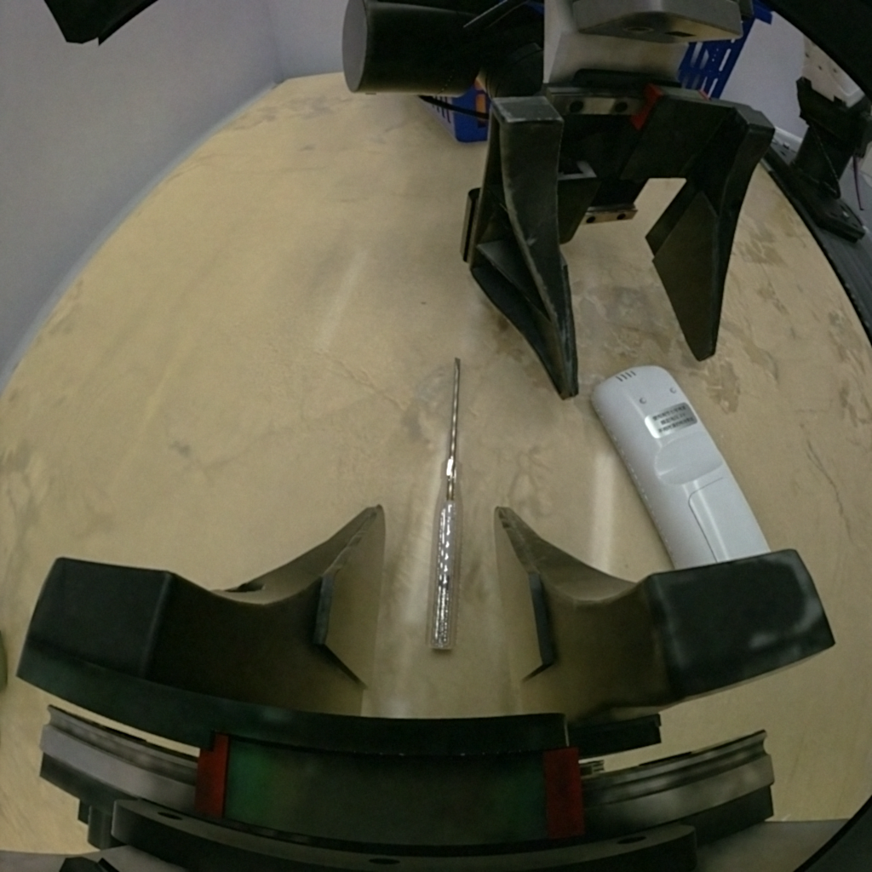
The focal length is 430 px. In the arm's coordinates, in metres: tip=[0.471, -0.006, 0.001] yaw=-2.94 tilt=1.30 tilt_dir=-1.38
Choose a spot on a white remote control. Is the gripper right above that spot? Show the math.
White remote control: at (632, 415)
Where the gripper would land: (436, 527)
Error right in the picture ≈ 0.089 m
Error up in the picture ≈ 0.042 m
Picture right, in the arm's axes = (cos(yaw), sin(yaw)) = (cos(-2.94), sin(-2.94)) = (-0.980, -0.200)
Picture up, in the arm's axes = (-sin(yaw), cos(yaw)) = (0.200, -0.980)
Move = error right × picture right + error up × picture up = 0.089 × (-0.980, -0.200) + 0.042 × (0.200, -0.980) = (-0.079, -0.059) m
Target = tip + move = (0.471, -0.006) + (-0.079, -0.059) = (0.392, -0.065) m
Length of the move = √((-0.079)² + (-0.059)²) = 0.099 m
Lined up (within 0.02 m)? 0.099 ≥ 0.02, so no
